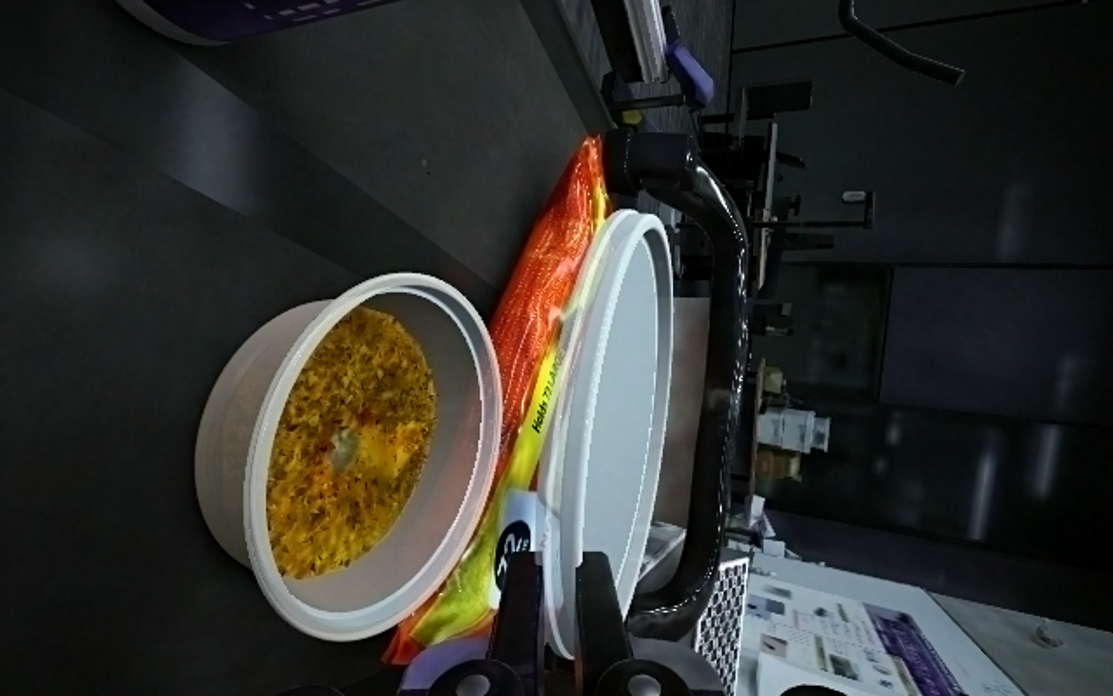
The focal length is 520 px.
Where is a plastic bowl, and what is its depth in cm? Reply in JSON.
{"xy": [465, 427], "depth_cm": 23.0}
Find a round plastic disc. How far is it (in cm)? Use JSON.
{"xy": [607, 435], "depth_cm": 13.3}
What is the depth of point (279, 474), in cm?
16.4
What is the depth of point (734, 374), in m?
0.451
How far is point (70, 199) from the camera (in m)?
0.120
